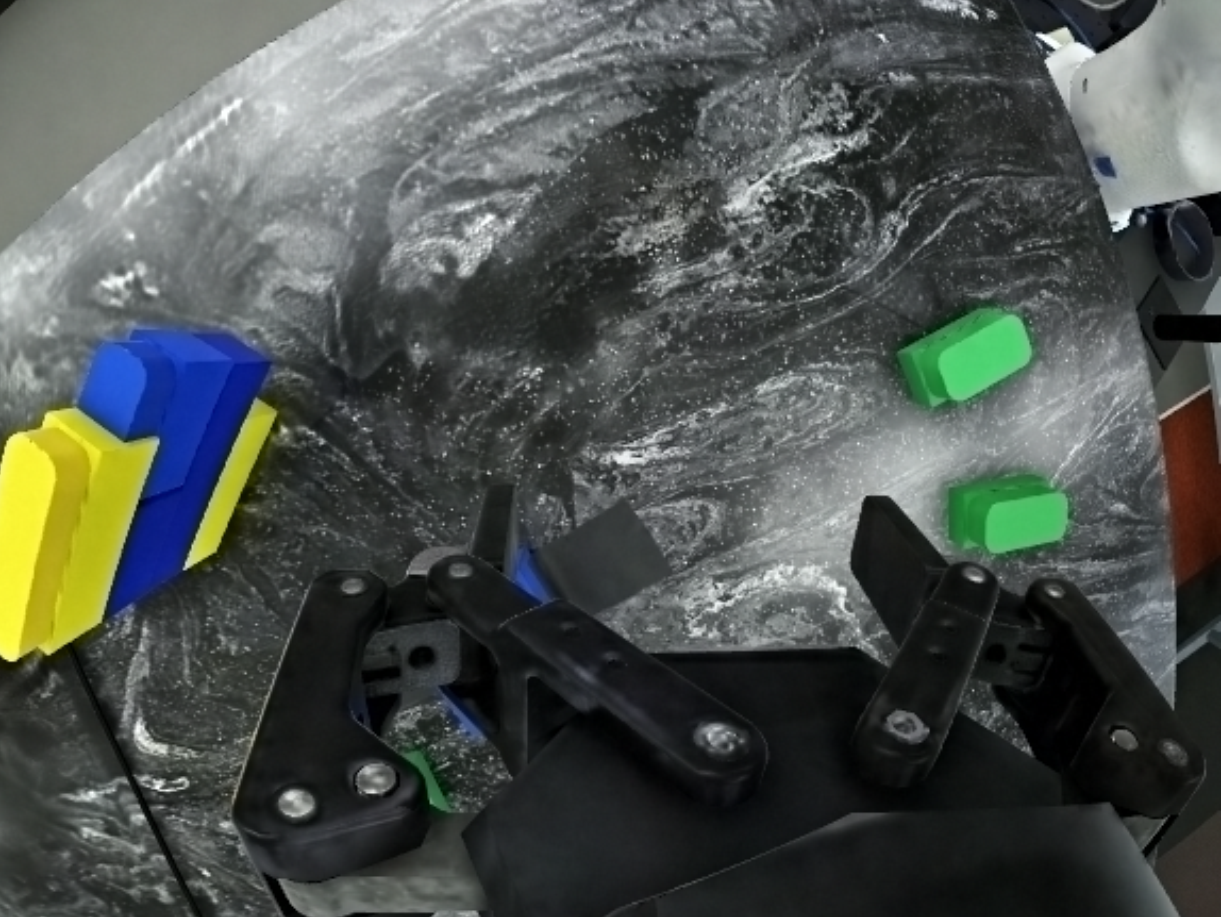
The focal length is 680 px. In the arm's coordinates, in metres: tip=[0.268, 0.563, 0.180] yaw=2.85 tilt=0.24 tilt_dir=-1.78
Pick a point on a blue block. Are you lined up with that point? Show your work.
Blue block: at (126, 581)
Where the gripper would land: (636, 429)
Offset right in the picture ~ -0.228 m
Offset up in the picture ~ -0.057 m
Picture right, in the arm's axes = (cos(yaw), sin(yaw)) = (cos(2.85), sin(2.85)) = (-0.958, 0.287)
Picture up, in the arm's axes = (-sin(yaw), cos(yaw)) = (-0.287, -0.958)
Move = offset right * picture right + offset up * picture up = -0.228 * (-0.958, 0.287) + (-0.057) * (-0.287, -0.958) = (0.235, -0.011) m
Goal = tip + move = (0.268, 0.563) + (0.235, -0.011) = (0.503, 0.552) m
Distance to move = sqrt(0.235**2 + (-0.011)**2) = 0.235 m
Lined up (within 0.02 m)? 0.235 >= 0.02, so no
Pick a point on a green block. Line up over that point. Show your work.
Green block: at (983, 360)
Where the gripper would land: (636, 429)
Offset right in the picture ~ 0.174 m
Offset up in the picture ~ 0.048 m
Picture right, in the arm's axes = (cos(yaw), sin(yaw)) = (cos(2.85), sin(2.85)) = (-0.958, 0.287)
Picture up, in the arm's axes = (-sin(yaw), cos(yaw)) = (-0.287, -0.958)
Move = offset right * picture right + offset up * picture up = 0.174 * (-0.958, 0.287) + 0.048 * (-0.287, -0.958) = (-0.180, 0.004) m
Goal = tip + move = (0.268, 0.563) + (-0.180, 0.004) = (0.088, 0.567) m
Distance to move = sqrt((-0.180)**2 + 0.004**2) = 0.180 m
Lined up already (within 0.02 m)? 0.180 >= 0.02, so no
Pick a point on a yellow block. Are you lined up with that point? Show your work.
Yellow block: at (262, 415)
Where the gripper would land: (636, 429)
Offset right in the picture ~ -0.191 m
Offset up in the picture ~ 0.008 m
Picture right, in the arm's axes = (cos(yaw), sin(yaw)) = (cos(2.85), sin(2.85)) = (-0.958, 0.287)
Picture up, in the arm's axes = (-sin(yaw), cos(yaw)) = (-0.287, -0.958)
Move = offset right * picture right + offset up * picture up = -0.191 * (-0.958, 0.287) + 0.008 * (-0.287, -0.958) = (0.181, -0.062) m
Goal = tip + move = (0.268, 0.563) + (0.181, -0.062) = (0.449, 0.501) m
Distance to move = sqrt(0.181**2 + (-0.062)**2) = 0.191 m
Lined up (within 0.02 m)? 0.191 >= 0.02, so no
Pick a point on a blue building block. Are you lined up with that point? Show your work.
Blue building block: at (186, 384)
Where the gripper would land: (636, 429)
Offset right in the picture ~ -0.179 m
Offset up in the picture ~ 0.030 m
Picture right, in the arm's axes = (cos(yaw), sin(yaw)) = (cos(2.85), sin(2.85)) = (-0.958, 0.287)
Picture up, in the arm's axes = (-sin(yaw), cos(yaw)) = (-0.287, -0.958)
Move = offset right * picture right + offset up * picture up = -0.179 * (-0.958, 0.287) + 0.030 * (-0.287, -0.958) = (0.163, -0.080) m
Goal = tip + move = (0.268, 0.563) + (0.163, -0.080) = (0.431, 0.483) m
Distance to move = sqrt(0.163**2 + (-0.080)**2) = 0.182 m
Lined up (within 0.02 m)? 0.182 >= 0.02, so no
